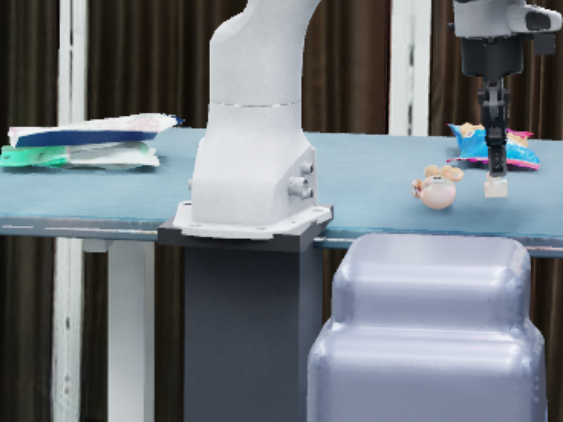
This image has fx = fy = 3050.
Between the spot at (470, 204) and the spot at (406, 338), the lens is nearest to the spot at (406, 338).
Judging by eye, the spot at (115, 164) is 13.3ft from the camera.
The spot at (470, 159) sits 13.4ft from the camera.
In camera coordinates, the spot at (184, 167) has a depth of 13.4ft.
